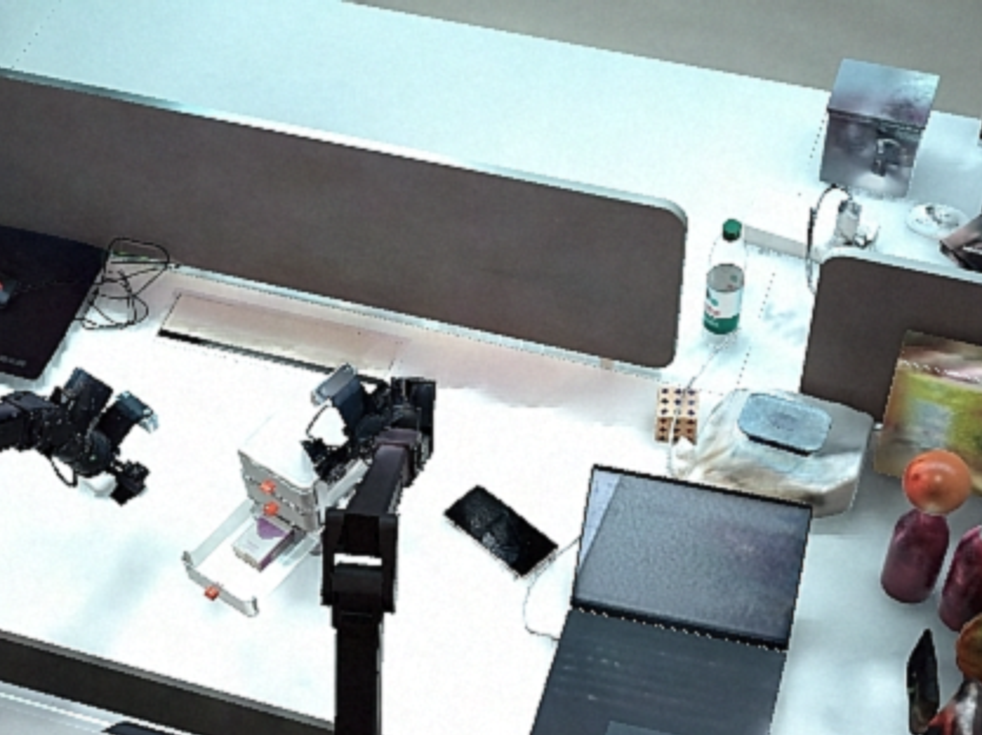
The real width of the silver-grey container is about 0.5 feet.
The z-distance from the camera to the silver-grey container is 9.3 feet.
